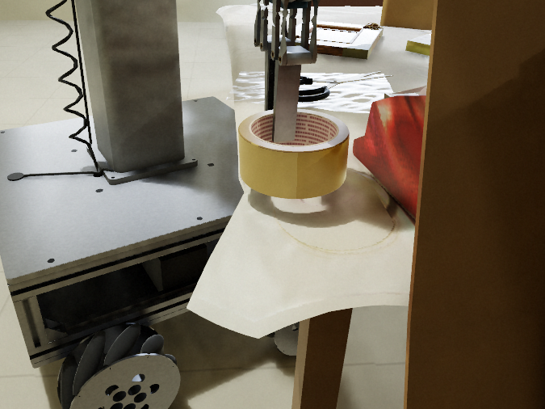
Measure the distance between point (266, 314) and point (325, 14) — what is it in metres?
1.095

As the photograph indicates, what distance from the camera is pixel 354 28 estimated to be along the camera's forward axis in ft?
3.398

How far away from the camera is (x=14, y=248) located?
2.325 ft

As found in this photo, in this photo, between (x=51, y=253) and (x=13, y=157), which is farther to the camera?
(x=13, y=157)

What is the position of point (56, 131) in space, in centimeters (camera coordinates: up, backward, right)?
(16.2, -107.6, -47.9)

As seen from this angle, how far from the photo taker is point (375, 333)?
1022 mm

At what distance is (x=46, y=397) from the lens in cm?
85.6

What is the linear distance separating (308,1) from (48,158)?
0.739 m

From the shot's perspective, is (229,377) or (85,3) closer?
(85,3)

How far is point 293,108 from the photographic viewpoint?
454mm

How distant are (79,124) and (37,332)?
1.813 feet

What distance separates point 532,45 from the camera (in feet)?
0.967

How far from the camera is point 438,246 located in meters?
0.310

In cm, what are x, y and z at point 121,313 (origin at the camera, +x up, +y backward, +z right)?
(-17.6, -79.3, -24.5)

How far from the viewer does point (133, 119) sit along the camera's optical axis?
0.859 metres

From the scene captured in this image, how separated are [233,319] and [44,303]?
0.622 meters
